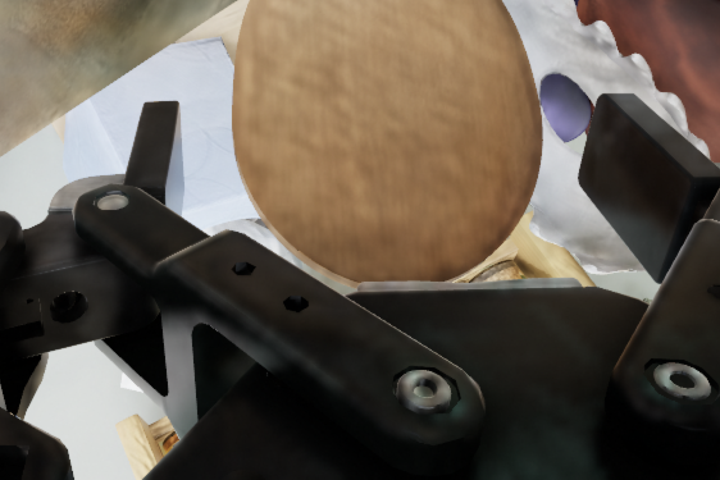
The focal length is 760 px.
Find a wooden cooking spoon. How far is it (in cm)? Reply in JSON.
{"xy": [418, 81], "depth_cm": 16.2}
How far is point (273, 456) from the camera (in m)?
0.08
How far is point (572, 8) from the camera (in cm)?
23.4
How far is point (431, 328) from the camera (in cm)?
9.2
